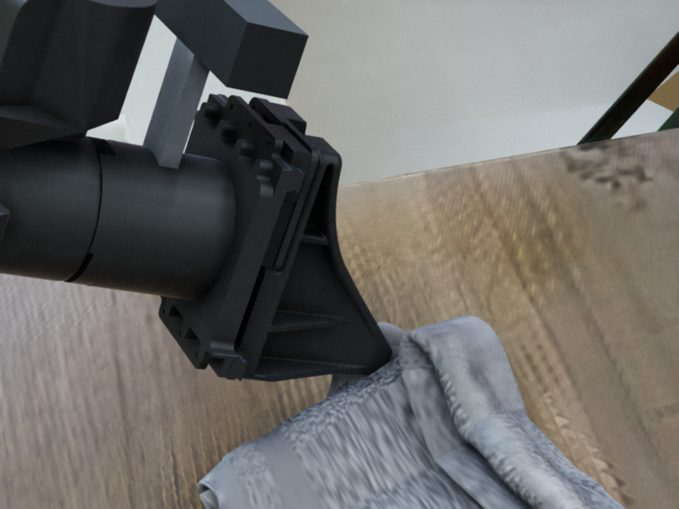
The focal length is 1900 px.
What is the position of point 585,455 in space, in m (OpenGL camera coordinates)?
(0.108, -0.088, -0.832)

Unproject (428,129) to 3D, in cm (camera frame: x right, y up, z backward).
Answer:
(9.8, 13.8, -209.2)

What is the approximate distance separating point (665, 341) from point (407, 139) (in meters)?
1.213

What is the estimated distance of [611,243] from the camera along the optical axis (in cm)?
93.0

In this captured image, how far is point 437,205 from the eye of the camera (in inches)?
37.43

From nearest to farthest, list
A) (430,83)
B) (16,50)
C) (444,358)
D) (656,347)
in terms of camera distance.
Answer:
(16,50), (444,358), (656,347), (430,83)

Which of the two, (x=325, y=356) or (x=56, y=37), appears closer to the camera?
(x=56, y=37)

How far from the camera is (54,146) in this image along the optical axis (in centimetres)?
70.3

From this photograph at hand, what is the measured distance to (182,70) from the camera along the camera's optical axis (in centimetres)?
71.7

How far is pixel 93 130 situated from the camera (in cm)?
209.6

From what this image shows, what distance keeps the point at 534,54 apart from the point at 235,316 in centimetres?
149.9

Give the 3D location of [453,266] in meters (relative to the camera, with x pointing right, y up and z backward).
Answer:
(0.055, -0.006, -0.918)

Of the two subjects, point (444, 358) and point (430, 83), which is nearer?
point (444, 358)

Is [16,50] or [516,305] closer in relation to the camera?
[16,50]

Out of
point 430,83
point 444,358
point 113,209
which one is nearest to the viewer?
point 113,209

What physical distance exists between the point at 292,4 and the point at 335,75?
5.77 inches

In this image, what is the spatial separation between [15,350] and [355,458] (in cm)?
18.7

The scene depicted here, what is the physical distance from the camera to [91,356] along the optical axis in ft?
2.876

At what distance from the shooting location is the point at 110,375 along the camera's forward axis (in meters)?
0.868

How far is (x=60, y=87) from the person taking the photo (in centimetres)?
67.0

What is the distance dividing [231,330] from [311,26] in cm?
152.4

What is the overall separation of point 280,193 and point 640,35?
155.7 cm

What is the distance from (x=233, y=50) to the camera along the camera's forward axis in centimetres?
67.9
